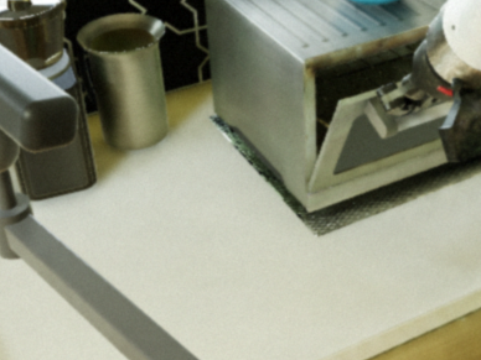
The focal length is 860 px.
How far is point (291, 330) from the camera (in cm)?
100.2
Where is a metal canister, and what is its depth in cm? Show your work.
Pixel: (136, 89)
Opposite edges: (119, 13), (125, 150)
Size in the image = sqrt((125 - 119)**2 + (150 - 13)**2) = 137 px
Actual size ~ 21.3 cm
Depth = focal length * actual size / size in the image = 860 * 21.3 / 137 = 133.7 cm
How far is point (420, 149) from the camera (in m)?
1.177
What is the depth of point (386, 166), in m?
1.169
